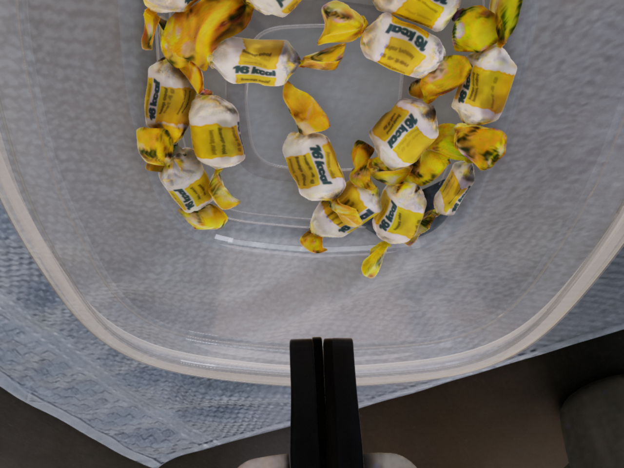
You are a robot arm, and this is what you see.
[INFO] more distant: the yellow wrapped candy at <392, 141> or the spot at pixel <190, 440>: spot at pixel <190, 440>
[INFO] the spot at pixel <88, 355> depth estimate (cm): 26
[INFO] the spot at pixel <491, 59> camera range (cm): 15
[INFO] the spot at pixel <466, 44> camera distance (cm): 15
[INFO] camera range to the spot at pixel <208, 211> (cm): 19
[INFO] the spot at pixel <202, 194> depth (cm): 18
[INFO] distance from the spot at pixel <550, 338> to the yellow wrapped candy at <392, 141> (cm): 17
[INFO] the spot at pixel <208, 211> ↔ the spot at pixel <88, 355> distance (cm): 13
